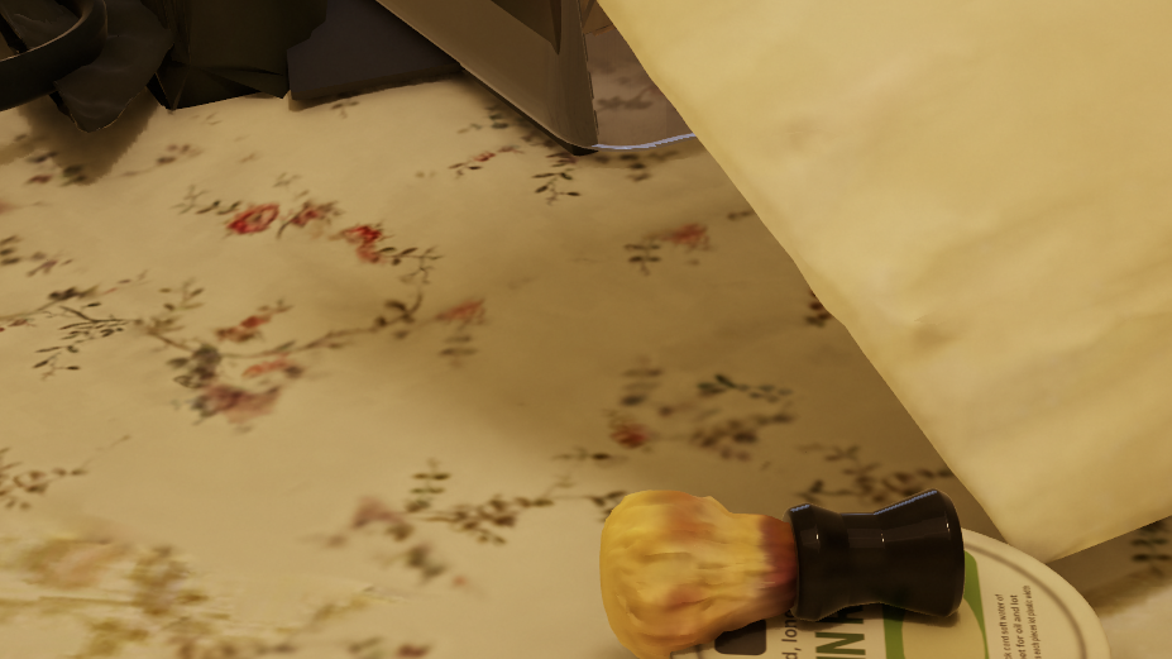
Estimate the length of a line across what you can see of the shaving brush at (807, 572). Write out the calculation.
Real size: about 10.0 cm
Opposite edges: (600, 574), (964, 572)
Size in the image = sqrt((964 - 600)^2 + (574 - 572)^2) = 364 px
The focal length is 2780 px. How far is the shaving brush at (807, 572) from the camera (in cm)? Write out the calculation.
Distance from the camera = focal length * real size / size in the image = 2780 * 10.0 / 364 = 76.4 cm
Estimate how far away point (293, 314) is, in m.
1.023
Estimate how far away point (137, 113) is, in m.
1.200
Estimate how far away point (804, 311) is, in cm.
100.7
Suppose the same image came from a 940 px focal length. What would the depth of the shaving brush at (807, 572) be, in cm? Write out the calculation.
Distance from the camera = focal length * real size / size in the image = 940 * 10.0 / 364 = 25.8 cm
